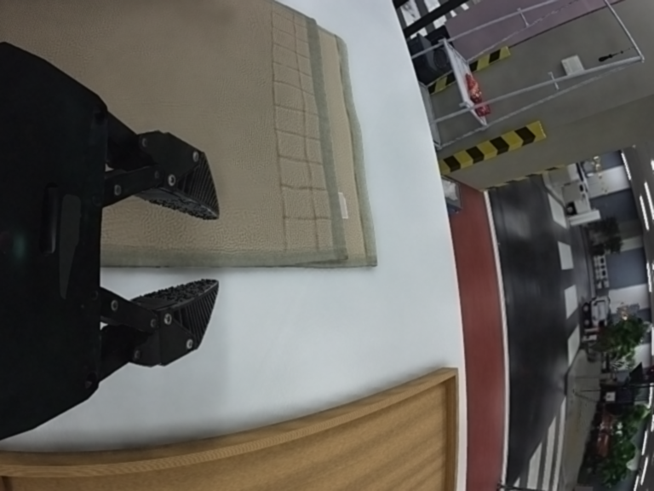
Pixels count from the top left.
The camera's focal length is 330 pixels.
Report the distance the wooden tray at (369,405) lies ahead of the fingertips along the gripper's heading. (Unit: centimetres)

10.1 centimetres.

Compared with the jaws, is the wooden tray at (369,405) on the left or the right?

Right.

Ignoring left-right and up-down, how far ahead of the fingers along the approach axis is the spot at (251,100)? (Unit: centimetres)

8.1 centimetres.

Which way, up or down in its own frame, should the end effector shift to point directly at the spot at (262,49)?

Up.

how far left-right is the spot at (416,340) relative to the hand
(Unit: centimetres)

Right 16.5 centimetres.

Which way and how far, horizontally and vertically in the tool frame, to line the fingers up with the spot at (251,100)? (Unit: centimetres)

Left 0.7 centimetres and up 14.2 centimetres.

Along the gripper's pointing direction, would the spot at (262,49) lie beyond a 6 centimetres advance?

Yes.

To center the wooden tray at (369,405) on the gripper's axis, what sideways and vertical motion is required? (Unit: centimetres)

Right 10.4 centimetres and down 14.8 centimetres.

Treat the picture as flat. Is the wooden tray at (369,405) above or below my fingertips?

Below.

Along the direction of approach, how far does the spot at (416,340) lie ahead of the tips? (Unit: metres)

0.207 metres.

